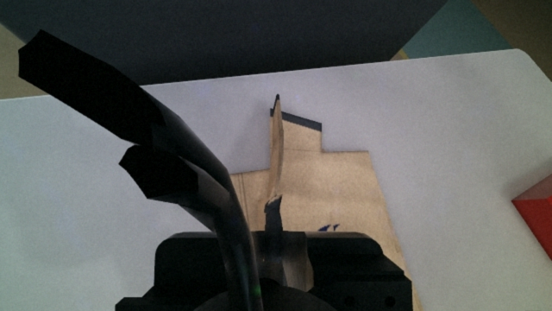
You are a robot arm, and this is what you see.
Along the viewing direction, how far away is the point at [104, 47]?
20.0 cm.
How far away does the point at [465, 257] sit from the point where this was shot?
25.2 cm.
How far would I have to move to get from the point at [147, 79] to the point at [104, 47] in a straight line?
5.9 cm.
Is the point at [147, 79] farther from the camera than the point at [508, 105], or is it the other way around?
The point at [508, 105].
Which object lies further away from the lens, the point at [505, 81] or the point at [251, 6]?
The point at [505, 81].
